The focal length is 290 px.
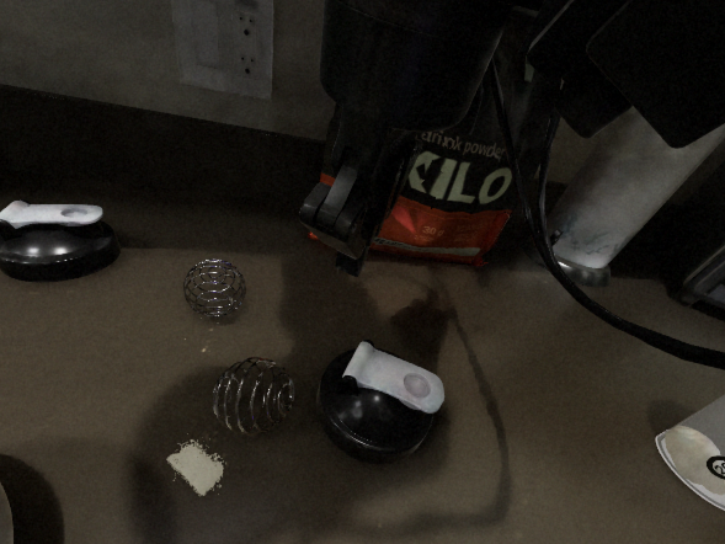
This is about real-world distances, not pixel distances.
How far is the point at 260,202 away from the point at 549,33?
0.471m

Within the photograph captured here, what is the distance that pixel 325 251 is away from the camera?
41.9 cm

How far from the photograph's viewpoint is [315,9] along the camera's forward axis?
40.7 cm

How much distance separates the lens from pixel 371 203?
0.171m

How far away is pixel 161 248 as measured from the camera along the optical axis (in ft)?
1.131

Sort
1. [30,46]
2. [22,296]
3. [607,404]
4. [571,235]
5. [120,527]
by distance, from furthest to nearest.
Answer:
[571,235] → [30,46] → [607,404] → [22,296] → [120,527]

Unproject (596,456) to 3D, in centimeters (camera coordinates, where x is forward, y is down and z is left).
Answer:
(24.7, 16.5, -20.5)

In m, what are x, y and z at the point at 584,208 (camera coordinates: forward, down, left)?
(0.492, -0.093, -0.351)

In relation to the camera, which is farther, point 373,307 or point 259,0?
point 259,0

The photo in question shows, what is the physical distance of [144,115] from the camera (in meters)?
0.408

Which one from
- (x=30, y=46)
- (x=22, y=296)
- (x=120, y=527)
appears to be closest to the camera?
(x=120, y=527)

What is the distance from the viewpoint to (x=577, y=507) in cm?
20.7

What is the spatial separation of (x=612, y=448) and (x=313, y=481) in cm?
27.2

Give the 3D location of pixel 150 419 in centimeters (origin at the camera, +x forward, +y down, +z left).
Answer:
(19.0, 10.6, 14.9)

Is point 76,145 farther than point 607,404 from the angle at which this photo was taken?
Yes

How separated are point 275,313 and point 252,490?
16.2 cm

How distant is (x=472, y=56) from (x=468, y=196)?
270mm

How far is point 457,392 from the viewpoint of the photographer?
10.61 inches

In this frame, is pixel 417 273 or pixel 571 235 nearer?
pixel 417 273

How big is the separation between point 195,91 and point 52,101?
6.63 inches

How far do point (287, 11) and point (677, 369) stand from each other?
674 millimetres

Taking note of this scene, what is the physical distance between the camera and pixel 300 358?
0.854 feet

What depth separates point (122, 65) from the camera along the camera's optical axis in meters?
0.392
